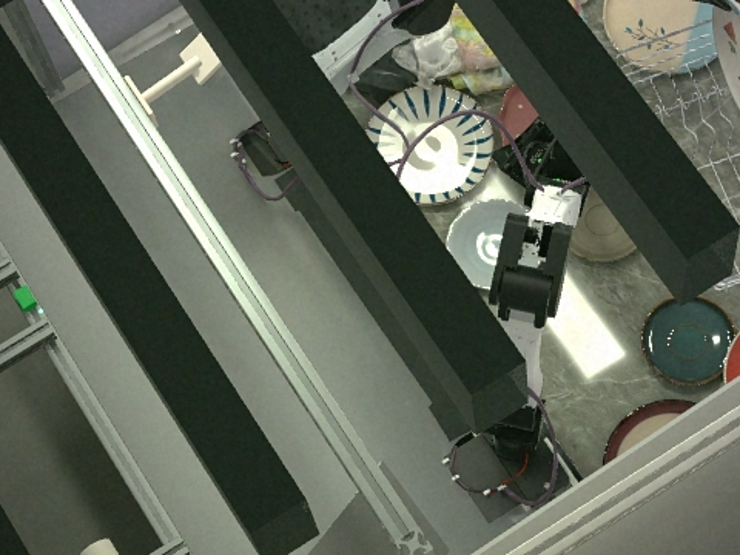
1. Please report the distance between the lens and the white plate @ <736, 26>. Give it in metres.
3.41 meters.
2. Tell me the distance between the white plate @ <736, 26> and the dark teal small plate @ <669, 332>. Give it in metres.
0.46 meters.
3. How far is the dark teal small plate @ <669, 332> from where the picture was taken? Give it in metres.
3.48 meters.
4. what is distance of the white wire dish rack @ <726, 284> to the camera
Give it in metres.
3.44 meters.
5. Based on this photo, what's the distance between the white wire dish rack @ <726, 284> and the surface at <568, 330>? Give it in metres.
0.25 meters.
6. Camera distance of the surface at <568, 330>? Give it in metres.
3.50 meters.
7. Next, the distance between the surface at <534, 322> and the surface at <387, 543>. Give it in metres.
0.36 meters.
